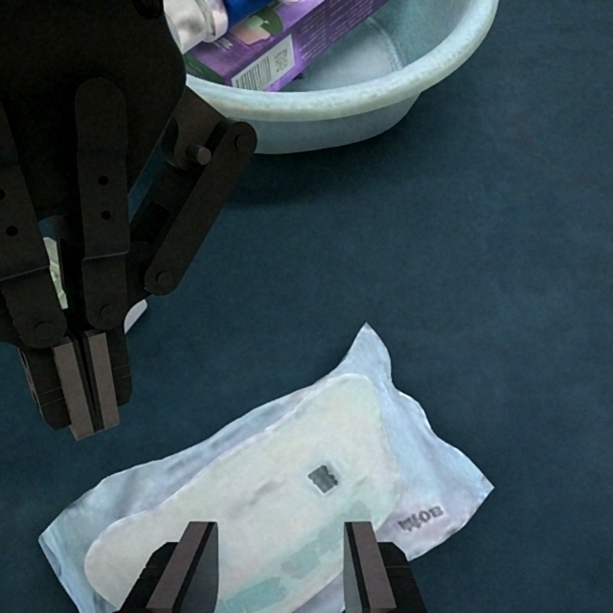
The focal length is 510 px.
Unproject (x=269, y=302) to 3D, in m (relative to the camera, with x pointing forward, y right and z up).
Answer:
(0.313, -0.022, 0.003)

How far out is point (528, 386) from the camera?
288mm

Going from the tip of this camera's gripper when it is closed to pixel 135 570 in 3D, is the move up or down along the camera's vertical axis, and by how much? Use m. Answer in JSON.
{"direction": "down", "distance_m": 0.028}

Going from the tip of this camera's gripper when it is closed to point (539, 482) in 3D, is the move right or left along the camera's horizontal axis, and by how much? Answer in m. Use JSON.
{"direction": "right", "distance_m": 0.127}

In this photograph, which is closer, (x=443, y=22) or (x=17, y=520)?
(x=17, y=520)

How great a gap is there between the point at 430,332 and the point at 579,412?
0.295 feet

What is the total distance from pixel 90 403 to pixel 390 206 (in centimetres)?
24.2

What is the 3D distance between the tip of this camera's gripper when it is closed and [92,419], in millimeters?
76

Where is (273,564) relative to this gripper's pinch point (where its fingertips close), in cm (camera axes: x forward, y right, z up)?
(6.8, -0.6, -3.3)

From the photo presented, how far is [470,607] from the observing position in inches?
9.49

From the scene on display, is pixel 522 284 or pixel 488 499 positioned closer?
pixel 488 499

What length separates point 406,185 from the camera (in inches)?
13.85

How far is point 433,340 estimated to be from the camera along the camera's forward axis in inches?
11.85

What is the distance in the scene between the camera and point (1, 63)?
0.11 meters

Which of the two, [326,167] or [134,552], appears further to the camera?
[326,167]

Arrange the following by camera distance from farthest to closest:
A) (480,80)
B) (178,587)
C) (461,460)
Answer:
(480,80) → (461,460) → (178,587)

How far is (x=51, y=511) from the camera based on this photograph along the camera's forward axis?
0.859 ft

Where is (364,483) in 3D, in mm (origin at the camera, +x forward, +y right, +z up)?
(206, 23, -71)

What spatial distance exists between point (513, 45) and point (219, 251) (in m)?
0.29

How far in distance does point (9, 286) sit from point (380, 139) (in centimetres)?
29.6

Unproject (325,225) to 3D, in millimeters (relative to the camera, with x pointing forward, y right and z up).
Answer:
(338, 12, 53)

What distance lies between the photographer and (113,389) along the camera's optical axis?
0.534 feet

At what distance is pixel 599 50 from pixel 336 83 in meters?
0.21

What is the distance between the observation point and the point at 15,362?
0.30 m

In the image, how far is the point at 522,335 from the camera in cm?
30.2

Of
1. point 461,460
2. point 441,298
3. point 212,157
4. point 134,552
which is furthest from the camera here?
point 441,298

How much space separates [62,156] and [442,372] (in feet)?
0.75
